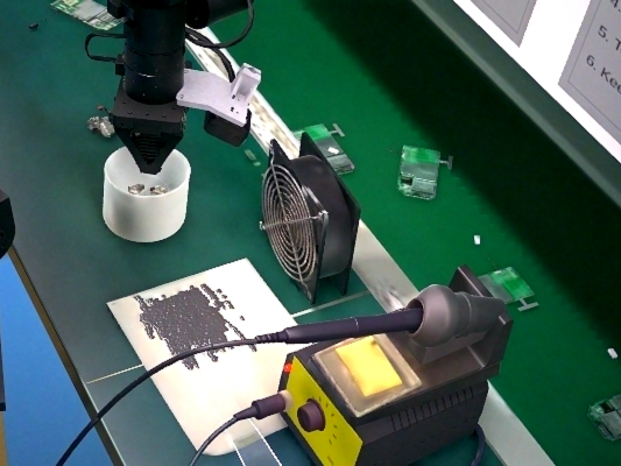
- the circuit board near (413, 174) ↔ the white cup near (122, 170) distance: 1.1 feet
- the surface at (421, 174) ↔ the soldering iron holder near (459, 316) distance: 1.4 feet
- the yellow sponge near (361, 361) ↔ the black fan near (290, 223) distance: 0.7 feet
